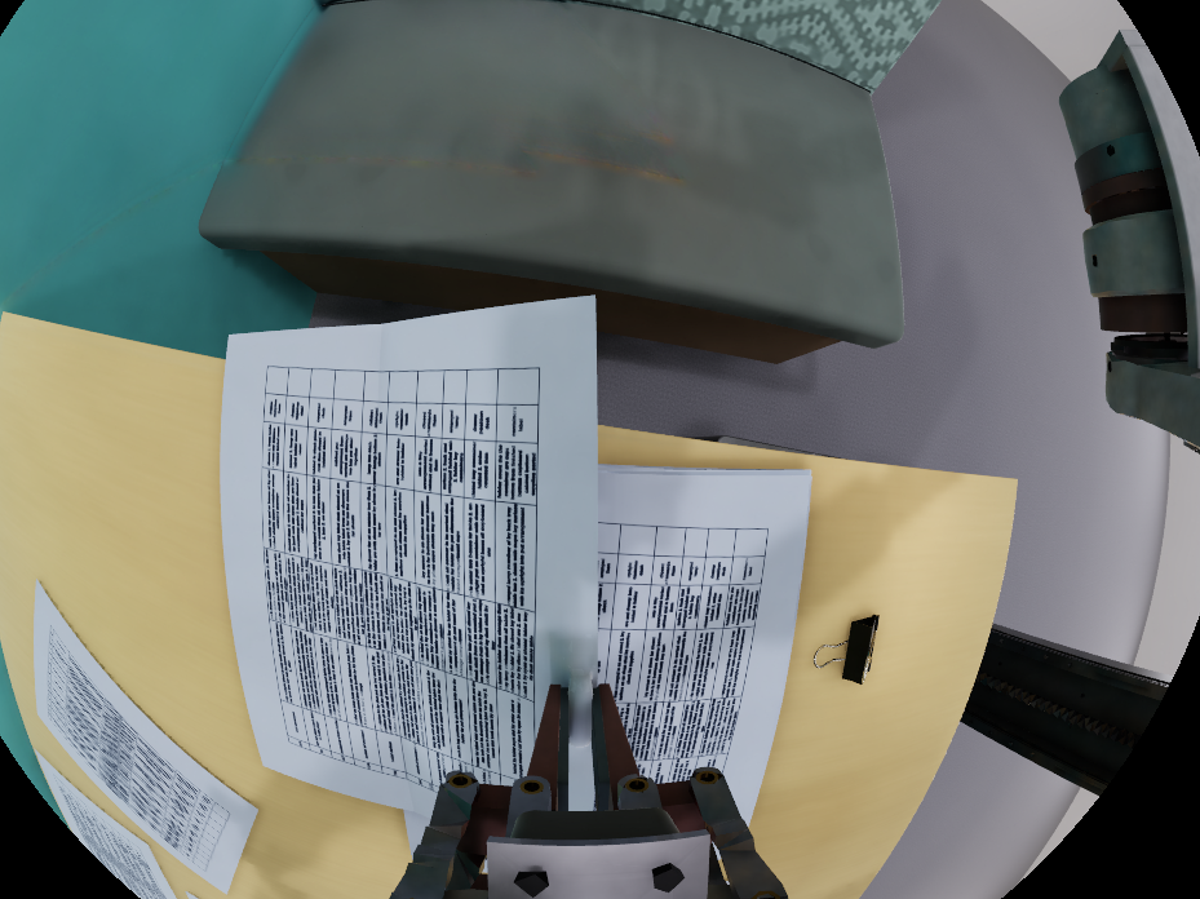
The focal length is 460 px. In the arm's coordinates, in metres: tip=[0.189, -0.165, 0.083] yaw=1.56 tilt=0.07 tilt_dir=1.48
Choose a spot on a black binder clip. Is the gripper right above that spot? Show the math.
Black binder clip: pixel (859, 640)
Spot straight below the gripper: (570, 651)
Error right in the picture ≈ 0.176 m
Error up in the picture ≈ -0.023 m (measured parallel to the ground, though from here the point appears above the landing spot)
Picture right, in the arm's axes = (cos(yaw), sin(yaw)) = (cos(1.56), sin(1.56)) = (0.011, 1.000)
Picture up, in the arm's axes = (-sin(yaw), cos(yaw)) = (-1.000, 0.011)
Move = error right * picture right + error up * picture up = 0.176 * (0.011, 1.000) + (-0.023) * (-1.000, 0.011) = (0.025, 0.176) m
Goal = tip + move = (0.189, -0.165) + (0.025, 0.176) = (0.214, 0.011) m
Distance to move = sqrt(0.025^2 + 0.176^2) = 0.178 m
Lined up (within 0.02 m)? 0.178 >= 0.02, so no
